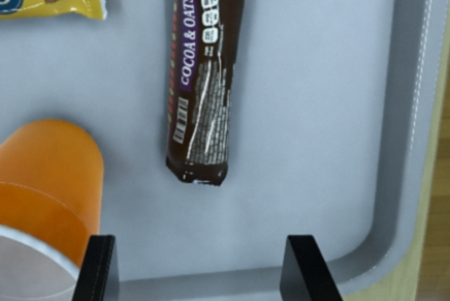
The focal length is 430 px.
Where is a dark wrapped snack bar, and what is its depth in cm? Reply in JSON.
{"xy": [220, 3], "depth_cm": 19.5}
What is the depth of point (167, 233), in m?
0.29
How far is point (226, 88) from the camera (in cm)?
21.6
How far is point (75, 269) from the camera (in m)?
0.14
